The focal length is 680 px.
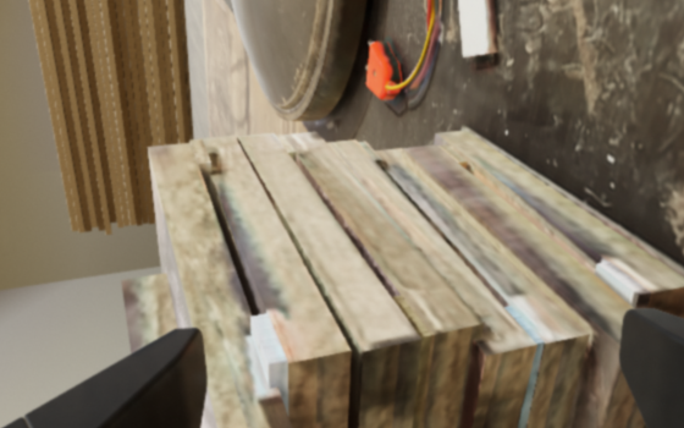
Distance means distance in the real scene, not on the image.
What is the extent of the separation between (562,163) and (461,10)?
116 mm

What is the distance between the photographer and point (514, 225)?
12.08 inches

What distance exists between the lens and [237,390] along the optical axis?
0.687ft

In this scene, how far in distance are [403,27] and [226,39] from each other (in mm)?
893

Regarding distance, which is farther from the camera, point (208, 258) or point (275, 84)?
point (275, 84)

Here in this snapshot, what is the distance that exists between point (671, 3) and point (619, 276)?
106 millimetres

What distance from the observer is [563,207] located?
319mm

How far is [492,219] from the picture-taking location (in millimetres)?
311

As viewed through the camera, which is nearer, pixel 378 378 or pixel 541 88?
pixel 378 378

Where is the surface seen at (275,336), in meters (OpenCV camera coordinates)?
(-0.021, 0.039, 0.218)

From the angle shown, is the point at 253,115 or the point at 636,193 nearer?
the point at 636,193

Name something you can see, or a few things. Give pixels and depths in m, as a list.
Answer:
- tangled extension cord (385, 62): 0.492 m
- white wooden strip (473, 1): 0.379 m

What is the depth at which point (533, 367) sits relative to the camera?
248mm

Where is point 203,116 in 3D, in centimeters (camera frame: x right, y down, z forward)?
(-36.5, -25.6, 180.7)

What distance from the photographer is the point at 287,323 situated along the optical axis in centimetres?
22.6

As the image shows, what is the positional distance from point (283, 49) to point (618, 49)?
0.36 meters

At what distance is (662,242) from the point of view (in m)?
0.28

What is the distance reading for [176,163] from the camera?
325 millimetres
